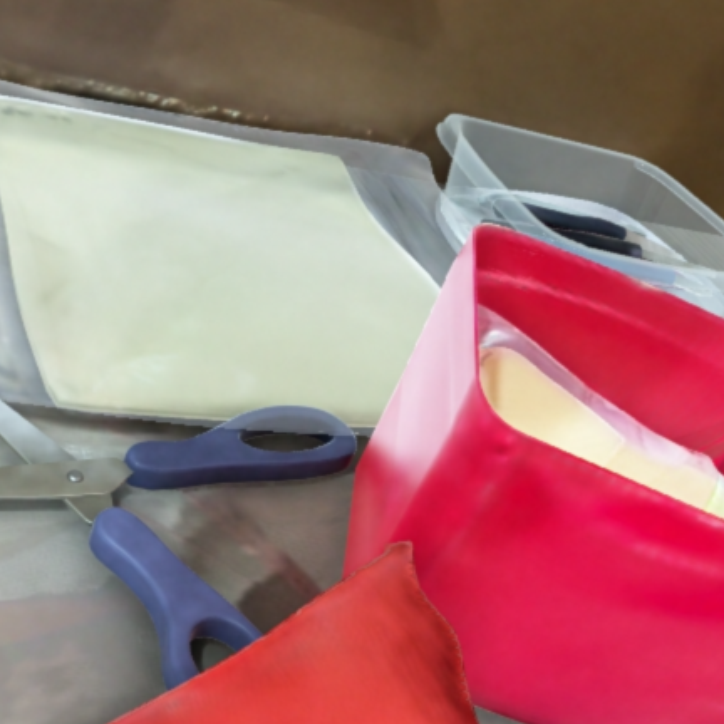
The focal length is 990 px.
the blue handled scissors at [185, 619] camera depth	28.9 centimetres
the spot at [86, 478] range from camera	32.2 centimetres
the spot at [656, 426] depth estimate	38.3 centimetres
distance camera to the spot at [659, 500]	25.9 centimetres
